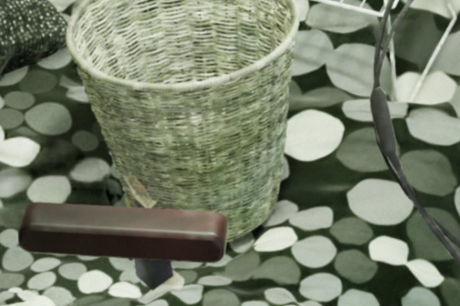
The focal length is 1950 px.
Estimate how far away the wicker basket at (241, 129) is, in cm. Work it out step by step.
Actual span ~ 24.7 cm
Edge pixels: (83, 86), (287, 109)
Span in the image = sqrt((287 - 83)**2 + (109 - 86)**2) = 205 px
Distance = focal length * actual span / span in the image = 1950 * 24.7 / 205 = 235.0 cm
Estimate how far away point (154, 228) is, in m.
1.615
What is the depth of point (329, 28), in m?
2.692
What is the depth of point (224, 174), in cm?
232.7
